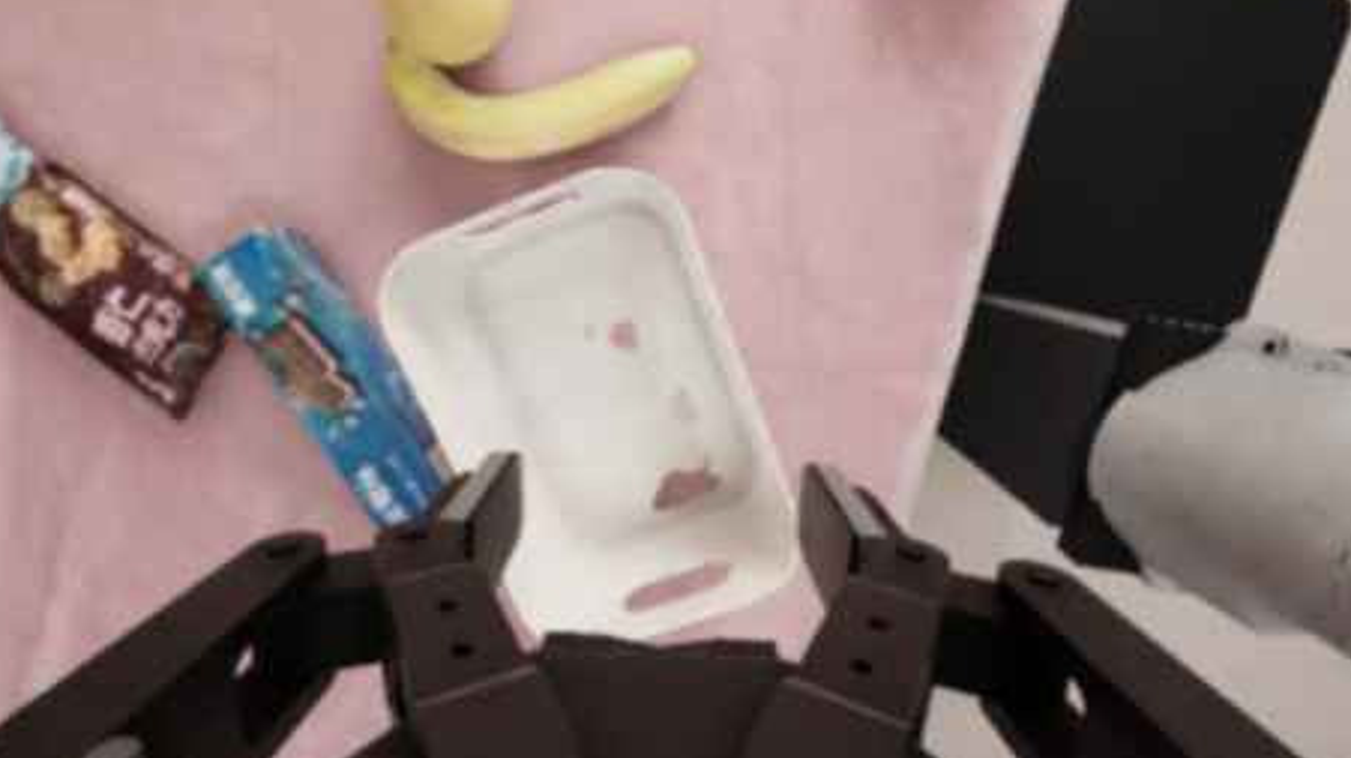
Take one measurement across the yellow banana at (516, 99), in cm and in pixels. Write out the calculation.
Physical size ≈ 16.1 cm
Opposite edges: (390, 97), (664, 103)
Size in pixels = √((664 - 390)² + (103 - 97)²) = 274 px
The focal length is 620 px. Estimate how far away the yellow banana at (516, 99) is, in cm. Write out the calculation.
Distance = focal length × physical size / size in pixels = 620 × 16.1 / 274 = 36.4 cm
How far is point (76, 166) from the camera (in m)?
0.408
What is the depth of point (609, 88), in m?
0.355
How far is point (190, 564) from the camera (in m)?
0.465
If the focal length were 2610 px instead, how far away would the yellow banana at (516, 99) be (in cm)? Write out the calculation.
Distance = focal length × physical size / size in pixels = 2610 × 16.1 / 274 = 153.4 cm
